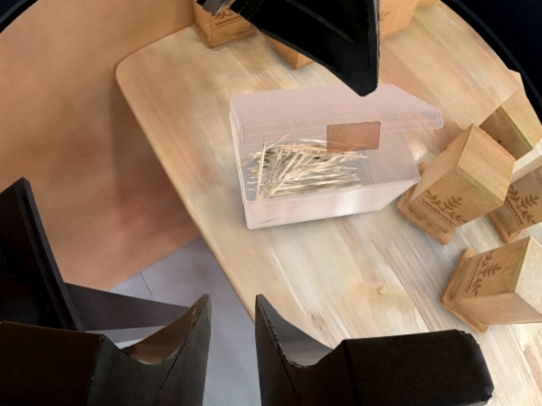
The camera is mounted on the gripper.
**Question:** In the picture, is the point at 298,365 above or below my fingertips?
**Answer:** In the picture, the point at 298,365 is below the fingertips.

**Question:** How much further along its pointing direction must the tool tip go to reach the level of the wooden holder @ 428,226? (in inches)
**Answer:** 3.7 in forward.

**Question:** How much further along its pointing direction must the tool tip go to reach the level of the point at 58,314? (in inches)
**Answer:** 1.1 in forward.

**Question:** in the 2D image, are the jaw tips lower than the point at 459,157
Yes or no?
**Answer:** Yes.

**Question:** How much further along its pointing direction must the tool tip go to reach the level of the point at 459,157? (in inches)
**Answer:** 3.0 in forward.

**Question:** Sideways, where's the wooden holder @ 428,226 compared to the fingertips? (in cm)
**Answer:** 15.4 cm right or so.

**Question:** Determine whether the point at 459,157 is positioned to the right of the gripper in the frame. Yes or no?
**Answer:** Yes

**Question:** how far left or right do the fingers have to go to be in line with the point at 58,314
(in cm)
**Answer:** For the point at 58,314: 13.1 cm left.

